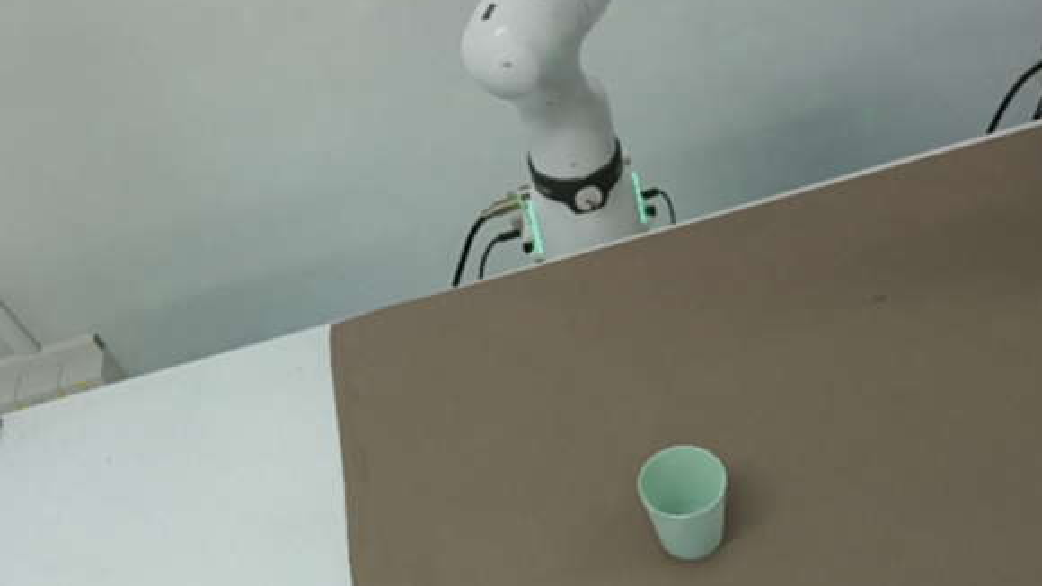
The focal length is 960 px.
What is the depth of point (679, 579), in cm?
86.7
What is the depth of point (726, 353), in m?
1.03
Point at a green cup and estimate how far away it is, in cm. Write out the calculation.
Pixel: (678, 479)
Endpoints: (681, 445), (681, 559)
Size in the image = 559 - 445 = 114 px
Real size ≈ 10.4 cm
Distance = focal length × real size / size in the image = 960 × 10.4 / 114 = 87.6 cm
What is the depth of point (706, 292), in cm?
109.5
